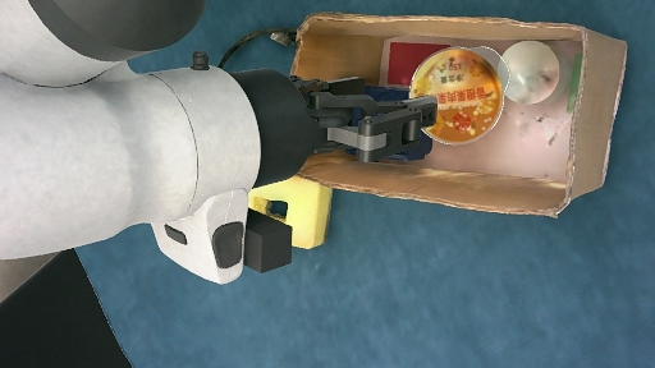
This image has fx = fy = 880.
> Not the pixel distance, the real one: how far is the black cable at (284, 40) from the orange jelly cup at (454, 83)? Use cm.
Approximately 21.9 centimeters.
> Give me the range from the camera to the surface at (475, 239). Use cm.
The camera is 82.1 centimeters from the surface at (475, 239).
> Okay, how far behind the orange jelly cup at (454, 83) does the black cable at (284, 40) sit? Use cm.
It's 14.3 centimeters deeper.
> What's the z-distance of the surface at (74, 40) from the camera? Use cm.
Roughly 39.3 centimeters.
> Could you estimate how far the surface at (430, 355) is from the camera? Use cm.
Depth: 85.2 centimeters.
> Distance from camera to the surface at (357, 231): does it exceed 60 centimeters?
yes
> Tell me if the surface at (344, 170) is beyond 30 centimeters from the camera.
yes
